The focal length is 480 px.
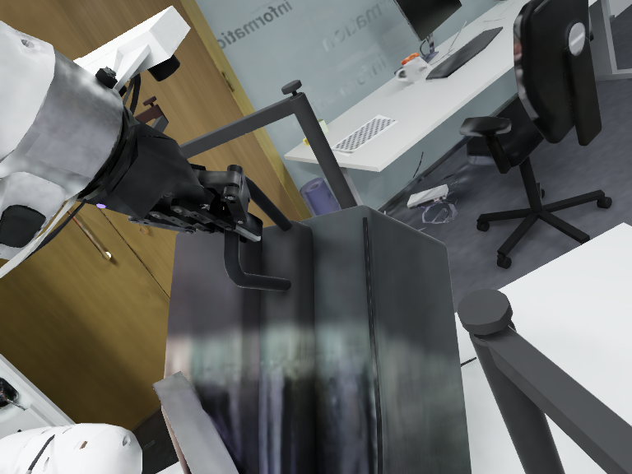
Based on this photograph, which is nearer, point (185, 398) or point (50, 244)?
point (185, 398)

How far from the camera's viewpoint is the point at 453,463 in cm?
57.0

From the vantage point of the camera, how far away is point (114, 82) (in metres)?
0.314

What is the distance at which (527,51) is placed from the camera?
1.575 meters

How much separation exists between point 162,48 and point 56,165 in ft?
0.354

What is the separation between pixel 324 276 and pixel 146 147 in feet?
0.854

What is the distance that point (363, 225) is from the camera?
51.1 cm

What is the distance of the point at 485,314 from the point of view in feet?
1.001

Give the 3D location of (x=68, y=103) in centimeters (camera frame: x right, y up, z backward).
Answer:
(-14.3, 7.7, -27.8)

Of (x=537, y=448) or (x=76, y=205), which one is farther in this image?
(x=76, y=205)

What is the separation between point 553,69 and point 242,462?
1688 mm

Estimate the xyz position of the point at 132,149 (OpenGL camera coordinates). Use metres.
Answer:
(-0.123, 0.059, -0.325)

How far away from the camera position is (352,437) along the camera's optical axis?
0.471 m

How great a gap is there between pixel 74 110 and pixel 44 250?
6.949 feet

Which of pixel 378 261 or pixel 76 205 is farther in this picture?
pixel 76 205

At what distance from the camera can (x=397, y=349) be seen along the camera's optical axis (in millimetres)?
513

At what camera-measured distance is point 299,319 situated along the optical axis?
50.5cm
